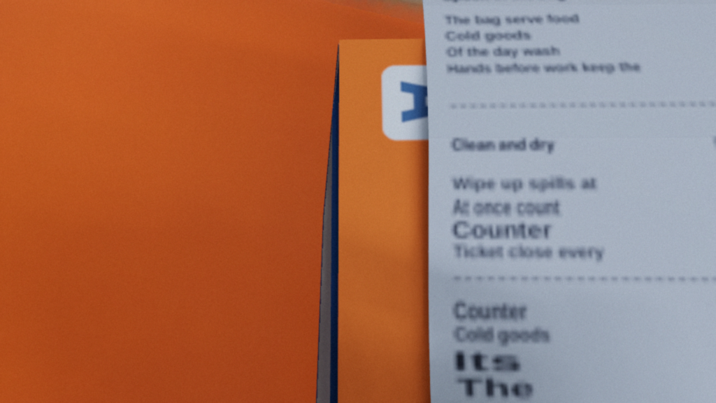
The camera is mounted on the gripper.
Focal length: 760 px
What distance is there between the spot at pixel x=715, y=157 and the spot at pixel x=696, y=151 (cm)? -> 0.4 centimeters
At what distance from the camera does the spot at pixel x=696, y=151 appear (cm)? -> 16.3 centimeters
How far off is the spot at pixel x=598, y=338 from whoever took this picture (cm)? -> 14.9 centimeters
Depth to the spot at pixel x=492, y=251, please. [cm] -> 15.6 centimeters
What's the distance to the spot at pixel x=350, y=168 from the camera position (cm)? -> 16.8 centimeters
